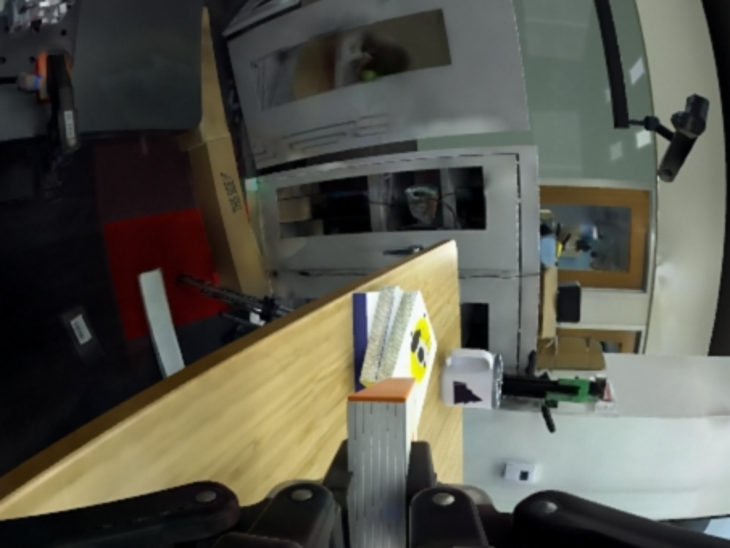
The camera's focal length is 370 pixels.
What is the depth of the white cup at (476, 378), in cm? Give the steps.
Actual span ≈ 9.3 cm
Opposite edges: (439, 375), (501, 380)
Apparent span = √((501 − 439)² + (380 − 375)²) = 62 px
Depth = focal length × actual span / apparent span = 370 × 9.3 / 62 = 55.5 cm
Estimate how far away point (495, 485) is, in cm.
129.0
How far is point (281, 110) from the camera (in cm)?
114.9
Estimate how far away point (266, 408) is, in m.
0.200
